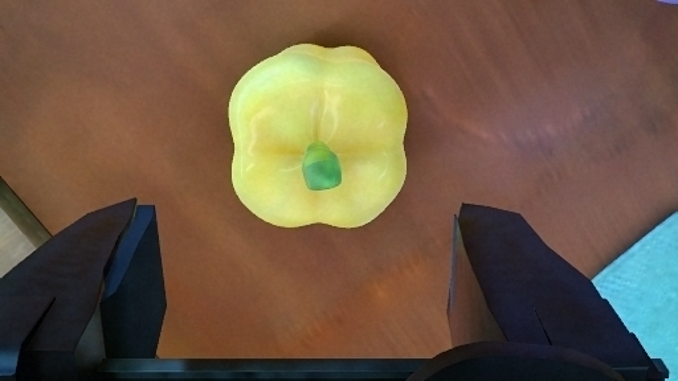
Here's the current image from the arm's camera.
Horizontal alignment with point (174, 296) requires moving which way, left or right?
Left
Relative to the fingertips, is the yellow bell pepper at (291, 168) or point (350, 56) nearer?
The yellow bell pepper at (291, 168)
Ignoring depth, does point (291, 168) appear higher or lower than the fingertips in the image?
Higher
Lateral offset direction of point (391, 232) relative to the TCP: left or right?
Right
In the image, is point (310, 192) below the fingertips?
No
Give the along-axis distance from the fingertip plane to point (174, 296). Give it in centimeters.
10.7 centimeters
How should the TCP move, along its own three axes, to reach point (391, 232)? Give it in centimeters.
Right: 2.3 centimeters; down: 4.4 centimeters; forward: 10.7 centimeters
